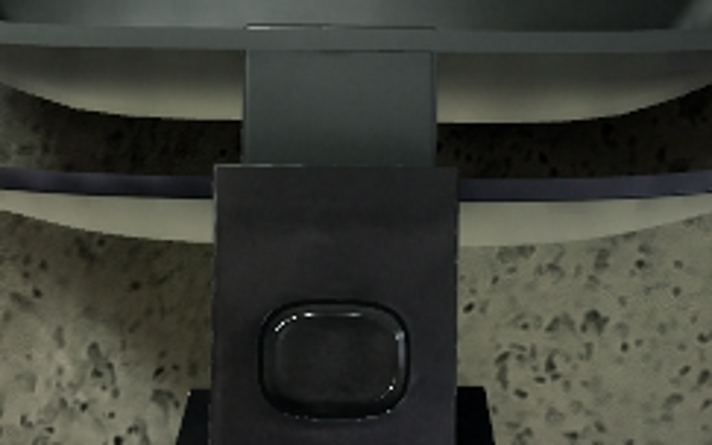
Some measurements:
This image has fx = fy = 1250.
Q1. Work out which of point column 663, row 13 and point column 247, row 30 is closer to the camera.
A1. Point column 247, row 30.

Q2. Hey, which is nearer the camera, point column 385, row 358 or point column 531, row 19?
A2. Point column 385, row 358.

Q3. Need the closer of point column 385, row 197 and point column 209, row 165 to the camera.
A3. Point column 385, row 197.

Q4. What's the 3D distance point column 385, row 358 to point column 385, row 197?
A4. 0.021m.

